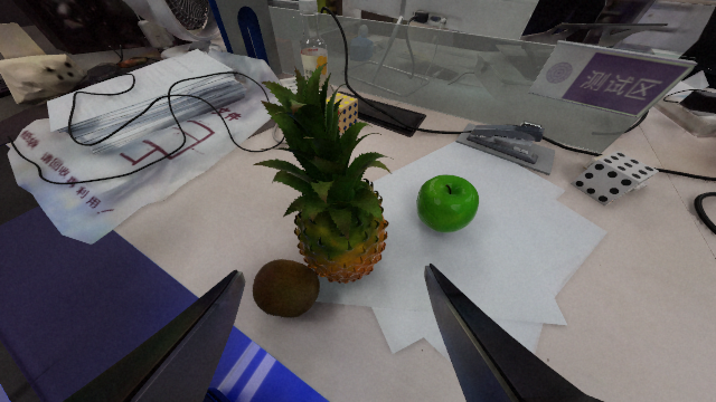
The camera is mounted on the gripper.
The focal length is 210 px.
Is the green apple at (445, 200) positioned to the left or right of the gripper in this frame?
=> right
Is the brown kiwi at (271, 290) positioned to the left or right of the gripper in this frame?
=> left
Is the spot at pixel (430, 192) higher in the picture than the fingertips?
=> yes
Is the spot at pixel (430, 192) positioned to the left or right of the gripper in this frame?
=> right
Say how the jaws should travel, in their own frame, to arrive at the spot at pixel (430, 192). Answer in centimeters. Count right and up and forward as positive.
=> (11.4, -4.1, 17.1)
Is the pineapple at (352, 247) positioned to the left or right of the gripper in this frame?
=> right
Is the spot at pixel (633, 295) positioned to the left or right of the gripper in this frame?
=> right
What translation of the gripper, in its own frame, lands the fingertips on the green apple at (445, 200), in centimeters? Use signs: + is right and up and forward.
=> (12.8, -4.3, 15.3)
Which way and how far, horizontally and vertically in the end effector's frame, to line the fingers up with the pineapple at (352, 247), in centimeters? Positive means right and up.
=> (1.2, -3.8)
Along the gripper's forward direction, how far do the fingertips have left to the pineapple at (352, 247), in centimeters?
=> 6.7
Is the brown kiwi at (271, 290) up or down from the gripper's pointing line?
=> down
